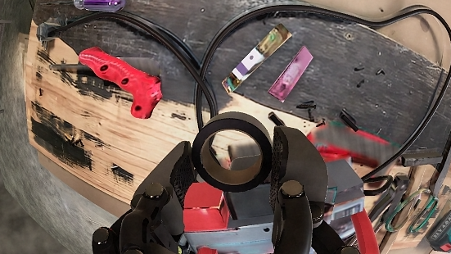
Query: Would you say the green handled scissors at pixel 435,183 is less than 6 in from the gripper's fingertips? Answer yes or no.
Result: No
Query: How far do I need to slide sideways to line up with the black power cord at pixel 46,32 in inches?
Result: 12.5 left
Query: In the wrist camera image, does the gripper need to move up or down to point straight at the wood handled hammer at pixel 417,174?
Result: down
Query: The black power cord at pixel 46,32 relative to the end effector axis, up/down, as seen from the wrist camera in inches?
Result: 3.4 up
Query: I need the approach-axis distance from the fingertips to the black power cord at pixel 46,32. Report lengths in inches. Number only.
Result: 5.1
Query: Before grasping the pink rectangular block at pixel 291,69, what lateral and vertical alignment move is needed in inches?
Result: 2.0 right, then 0.3 up
Query: In this wrist-cam shot, is the wood handled hammer at pixel 417,174 right of the fingers? Answer yes or no.
Result: Yes
